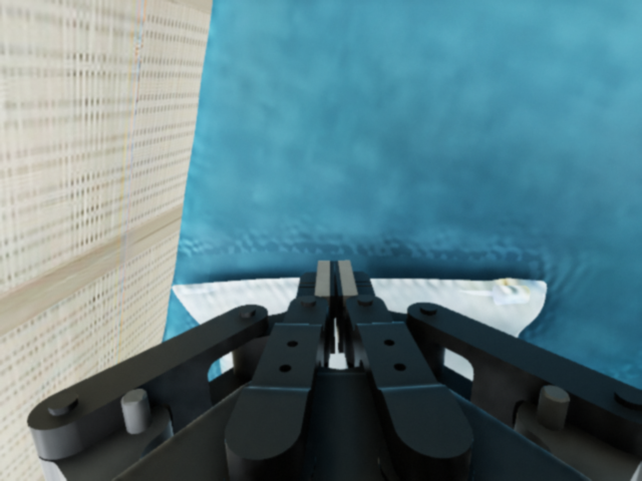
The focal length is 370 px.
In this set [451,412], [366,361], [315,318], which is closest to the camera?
[451,412]

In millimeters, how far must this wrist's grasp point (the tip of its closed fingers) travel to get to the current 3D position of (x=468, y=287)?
72

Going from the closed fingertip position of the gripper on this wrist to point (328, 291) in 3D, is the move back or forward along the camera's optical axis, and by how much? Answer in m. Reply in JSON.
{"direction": "back", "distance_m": 0.028}

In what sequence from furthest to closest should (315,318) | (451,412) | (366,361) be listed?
(315,318)
(366,361)
(451,412)

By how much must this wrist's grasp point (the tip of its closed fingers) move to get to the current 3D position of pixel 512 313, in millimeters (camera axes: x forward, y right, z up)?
(22, 85, -15)

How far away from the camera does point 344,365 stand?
7.65 inches

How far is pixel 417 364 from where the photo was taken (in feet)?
0.252

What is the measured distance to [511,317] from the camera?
0.176 metres

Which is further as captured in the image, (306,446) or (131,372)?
(131,372)

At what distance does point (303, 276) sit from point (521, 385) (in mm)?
86

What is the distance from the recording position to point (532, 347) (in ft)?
0.296

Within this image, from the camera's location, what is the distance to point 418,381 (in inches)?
2.82

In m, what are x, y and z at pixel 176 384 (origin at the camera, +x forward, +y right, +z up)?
(0.087, -0.034, -0.034)

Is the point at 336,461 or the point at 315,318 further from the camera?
the point at 315,318

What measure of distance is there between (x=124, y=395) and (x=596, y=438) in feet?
0.313

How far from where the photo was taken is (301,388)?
0.070 meters

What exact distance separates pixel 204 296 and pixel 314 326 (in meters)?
0.132

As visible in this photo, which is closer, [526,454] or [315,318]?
[526,454]

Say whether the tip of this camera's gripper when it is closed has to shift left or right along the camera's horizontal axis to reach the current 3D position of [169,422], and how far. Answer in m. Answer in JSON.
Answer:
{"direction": "left", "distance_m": 0.038}

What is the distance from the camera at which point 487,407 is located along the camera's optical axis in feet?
0.300

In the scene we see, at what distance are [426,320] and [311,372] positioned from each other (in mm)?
43

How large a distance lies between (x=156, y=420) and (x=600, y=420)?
0.090 metres

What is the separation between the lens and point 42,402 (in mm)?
75

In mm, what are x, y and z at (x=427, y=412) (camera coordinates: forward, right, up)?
(60, 17, -28)

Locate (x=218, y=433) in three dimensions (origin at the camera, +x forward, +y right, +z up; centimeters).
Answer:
(6.8, -1.9, -3.5)

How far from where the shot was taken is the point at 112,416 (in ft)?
0.249
